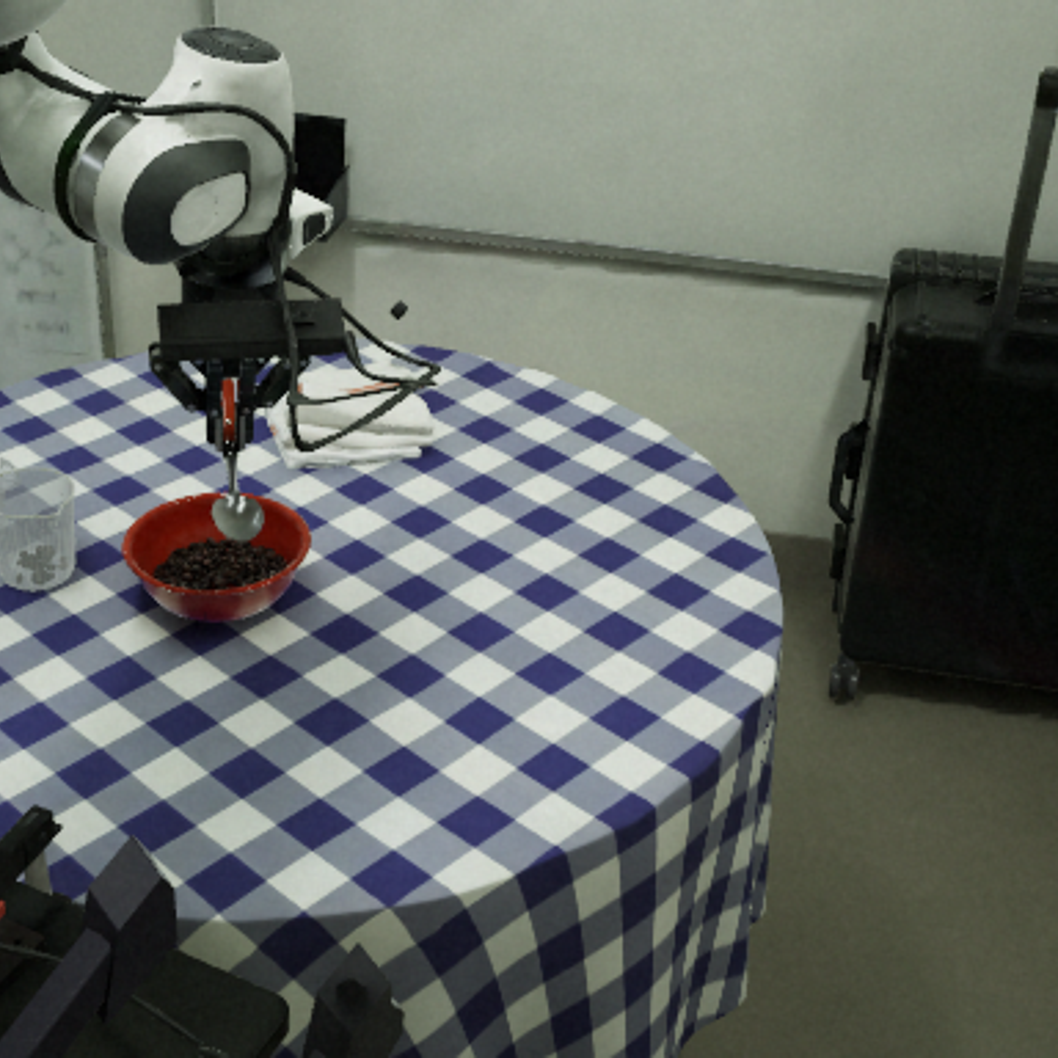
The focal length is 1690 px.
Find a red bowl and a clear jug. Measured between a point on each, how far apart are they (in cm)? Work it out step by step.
Red bowl: pixel (150, 549), depth: about 150.9 cm
Clear jug: pixel (17, 527), depth: about 145.7 cm
Offset in the image plane: about 10.7 cm
Depth offset = 150.9 - 145.7 = 5.2 cm
Distance = sqrt(offset in the image plane^2 + depth offset^2) = sqrt(10.7^2 + 5.2^2) = 11.9 cm
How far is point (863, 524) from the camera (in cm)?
242.3
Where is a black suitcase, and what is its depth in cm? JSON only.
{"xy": [982, 455], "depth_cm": 231.0}
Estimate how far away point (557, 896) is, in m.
1.251
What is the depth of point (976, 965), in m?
2.128
